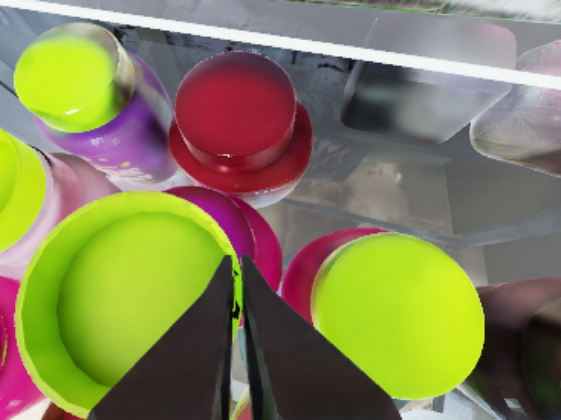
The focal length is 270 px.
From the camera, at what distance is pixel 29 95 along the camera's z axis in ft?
0.58

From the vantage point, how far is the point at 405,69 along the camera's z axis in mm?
271

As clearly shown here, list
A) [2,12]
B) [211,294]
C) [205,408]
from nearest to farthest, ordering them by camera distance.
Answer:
1. [205,408]
2. [211,294]
3. [2,12]

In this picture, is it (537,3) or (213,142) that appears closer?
(537,3)

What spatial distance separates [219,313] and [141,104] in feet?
0.70

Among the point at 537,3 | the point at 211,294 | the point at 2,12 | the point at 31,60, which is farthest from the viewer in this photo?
the point at 2,12

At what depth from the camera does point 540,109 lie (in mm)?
271

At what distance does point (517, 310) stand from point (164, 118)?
0.30 m

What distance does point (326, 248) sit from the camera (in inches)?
7.44

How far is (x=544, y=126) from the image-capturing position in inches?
10.74

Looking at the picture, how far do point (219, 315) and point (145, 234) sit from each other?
0.270 ft

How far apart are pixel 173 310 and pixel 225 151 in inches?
4.08

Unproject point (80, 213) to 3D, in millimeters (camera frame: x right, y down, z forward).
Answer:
(-86, 1, 103)

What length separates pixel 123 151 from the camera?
218 mm

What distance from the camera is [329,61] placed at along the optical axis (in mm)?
545

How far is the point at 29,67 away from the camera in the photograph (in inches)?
7.19

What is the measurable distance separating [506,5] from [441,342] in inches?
5.74

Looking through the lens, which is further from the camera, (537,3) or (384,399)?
(537,3)

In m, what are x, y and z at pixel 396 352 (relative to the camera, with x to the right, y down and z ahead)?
(0.058, 0.074, 0.149)

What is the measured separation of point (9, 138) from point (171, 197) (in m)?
0.13

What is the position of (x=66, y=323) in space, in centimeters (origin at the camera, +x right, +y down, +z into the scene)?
(-9.8, 5.1, 10.7)

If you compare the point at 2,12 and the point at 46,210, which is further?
the point at 2,12

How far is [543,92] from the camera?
10.71 inches
